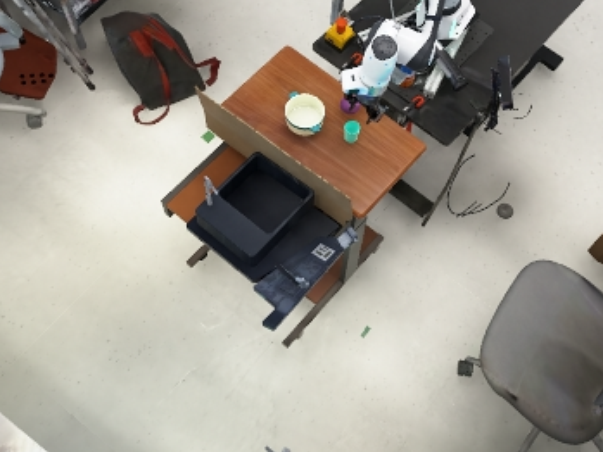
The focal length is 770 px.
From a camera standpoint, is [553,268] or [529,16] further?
[529,16]

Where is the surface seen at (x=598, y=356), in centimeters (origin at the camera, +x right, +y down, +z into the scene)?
(96.9, 42.6, 245.7)

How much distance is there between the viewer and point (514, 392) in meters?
2.395

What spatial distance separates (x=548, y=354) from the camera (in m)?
2.441

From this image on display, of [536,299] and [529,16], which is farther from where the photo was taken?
[529,16]

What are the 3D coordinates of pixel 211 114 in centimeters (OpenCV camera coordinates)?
(-28.4, -35.4, 248.4)

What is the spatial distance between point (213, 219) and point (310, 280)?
0.344 m

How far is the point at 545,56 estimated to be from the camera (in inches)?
137.34

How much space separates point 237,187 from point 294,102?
0.328 metres

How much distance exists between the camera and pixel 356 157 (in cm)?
245.0

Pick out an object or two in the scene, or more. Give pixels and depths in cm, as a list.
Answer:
- white pot [298,114]: 251.0 cm
- yellow emergency stop box [337,42]: 264.3 cm
- cardboard panel [215,113]: 242.8 cm
- black sink basin [261,192]: 248.8 cm

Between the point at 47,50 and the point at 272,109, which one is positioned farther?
the point at 47,50

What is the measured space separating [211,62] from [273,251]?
1.361 m

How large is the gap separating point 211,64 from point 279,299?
59.97 inches

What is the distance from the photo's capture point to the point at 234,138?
252.1cm

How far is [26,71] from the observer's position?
3443 millimetres

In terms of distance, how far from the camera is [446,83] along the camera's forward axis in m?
2.634

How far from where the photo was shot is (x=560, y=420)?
2.360 m
